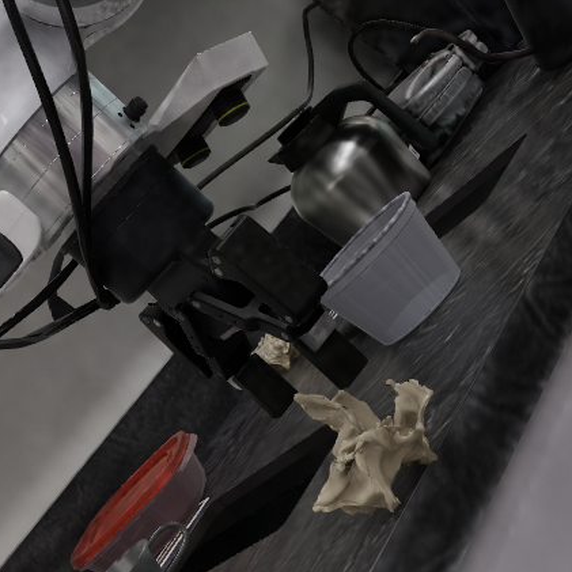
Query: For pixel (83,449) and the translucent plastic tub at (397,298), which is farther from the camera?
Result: pixel (83,449)
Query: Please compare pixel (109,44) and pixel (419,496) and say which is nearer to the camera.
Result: pixel (419,496)
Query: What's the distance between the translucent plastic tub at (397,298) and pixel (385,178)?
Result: around 53cm
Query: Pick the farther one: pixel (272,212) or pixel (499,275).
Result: pixel (272,212)
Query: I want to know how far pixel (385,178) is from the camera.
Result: around 148cm
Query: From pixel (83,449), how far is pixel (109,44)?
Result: around 61cm
